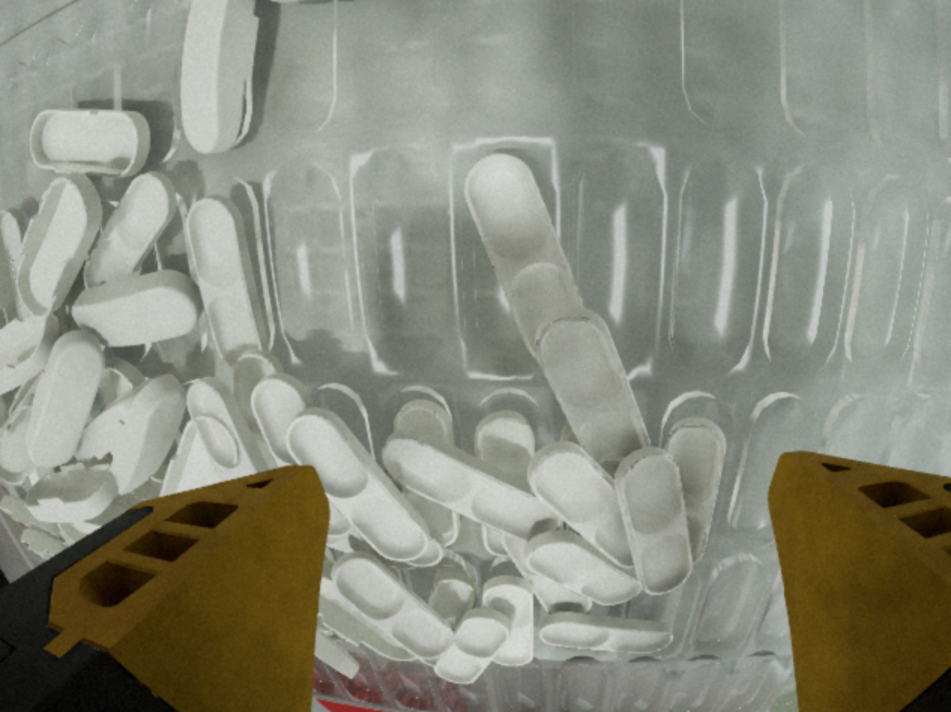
In the image from the wrist camera, what shift lines the gripper up on point (77, 448)? Reply in plain English.
=> Pointing the fingers straight at point (77, 448) calls for a shift of 20 centimetres left and 4 centimetres down.
Going by the picture from the wrist, should the gripper shift up or shift down to point at the white shell at (56, 134)? Reply in plain English.
=> In my own camera frame, to point at the white shell at (56, 134) I have to go up.
Measure how far the white insert at (326, 448) is from the gripper's fingertips. Reply in plain English.
=> The gap between the jaw tips and the white insert at (326, 448) is about 8 centimetres.
Tell me the distance from the camera to the white shell at (56, 134). Reply in plain English.
=> The photo places the white shell at (56, 134) at a depth of 12 centimetres.
